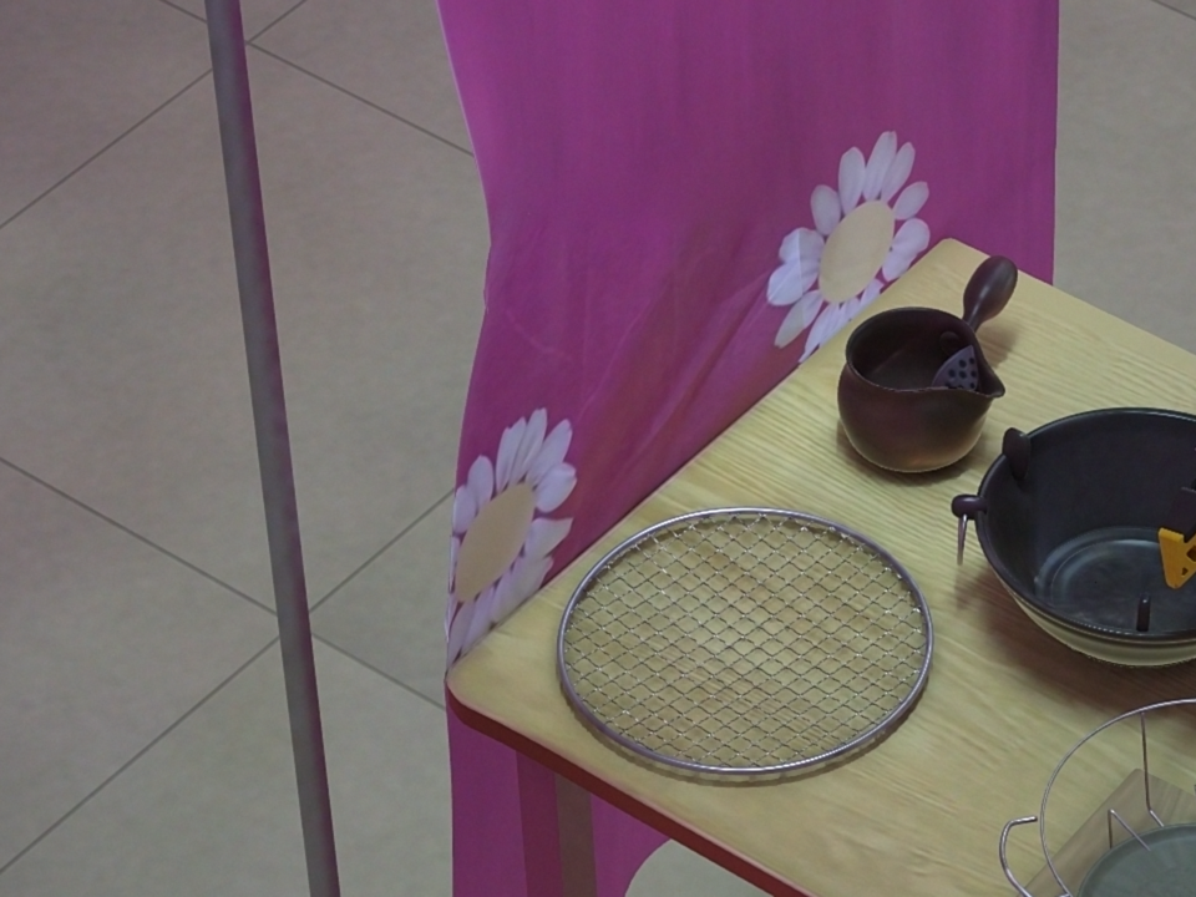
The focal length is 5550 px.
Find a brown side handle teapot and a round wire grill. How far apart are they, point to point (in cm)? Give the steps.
Brown side handle teapot: pixel (930, 374), depth ≈ 407.8 cm
Round wire grill: pixel (640, 750), depth ≈ 381.1 cm
Gap in the image plane ≈ 33.2 cm
Depth gap = 407.8 - 381.1 = 26.7 cm
Total distance = √(gap in the image plane² + depth gap²) = √(33.2² + 26.7²) = 42.6 cm
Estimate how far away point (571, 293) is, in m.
3.81
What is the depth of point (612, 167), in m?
3.79
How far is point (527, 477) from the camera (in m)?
3.87
